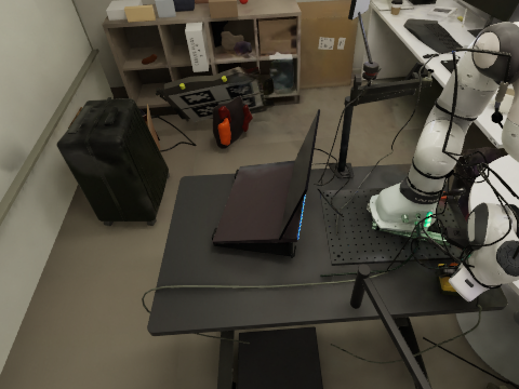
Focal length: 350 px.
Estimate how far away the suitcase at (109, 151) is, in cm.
205.3
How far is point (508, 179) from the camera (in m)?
1.46
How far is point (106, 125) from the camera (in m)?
1.91
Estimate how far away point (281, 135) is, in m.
2.86
